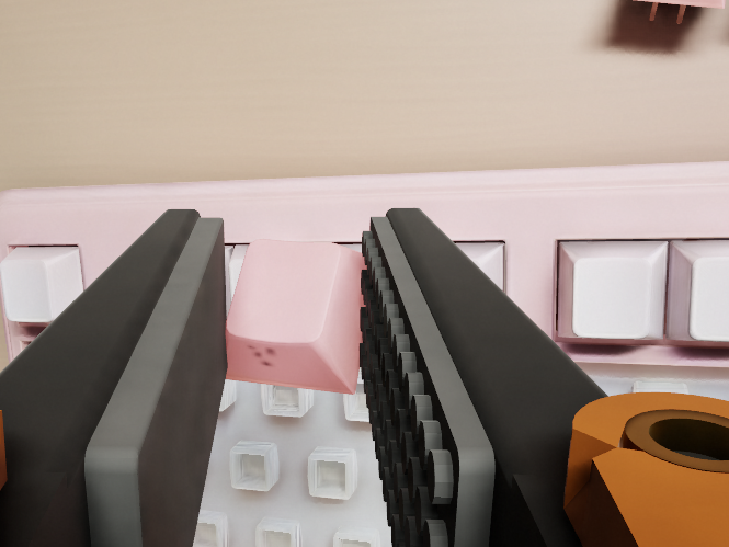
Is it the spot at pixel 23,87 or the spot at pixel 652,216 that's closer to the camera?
the spot at pixel 652,216
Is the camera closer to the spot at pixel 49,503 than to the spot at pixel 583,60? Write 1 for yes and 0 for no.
1
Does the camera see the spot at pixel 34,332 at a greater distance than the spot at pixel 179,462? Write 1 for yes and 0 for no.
1
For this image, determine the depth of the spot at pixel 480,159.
20.0 cm
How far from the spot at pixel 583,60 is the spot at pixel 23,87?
14.1 cm
